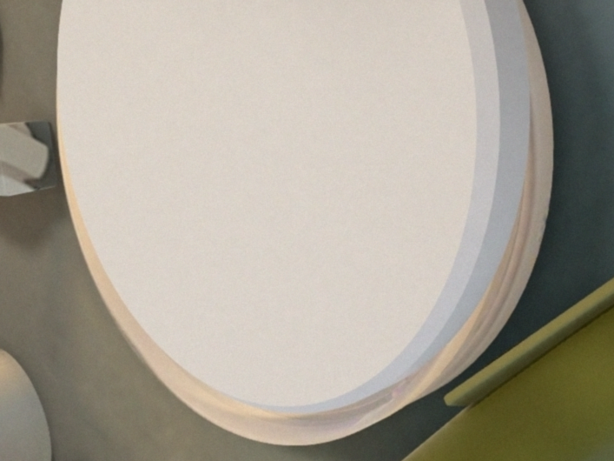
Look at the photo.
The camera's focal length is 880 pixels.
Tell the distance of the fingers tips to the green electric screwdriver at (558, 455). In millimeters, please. Approx. 132 mm.
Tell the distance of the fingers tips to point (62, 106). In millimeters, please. Approx. 230 mm.
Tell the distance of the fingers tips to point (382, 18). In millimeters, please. Approx. 135 mm.
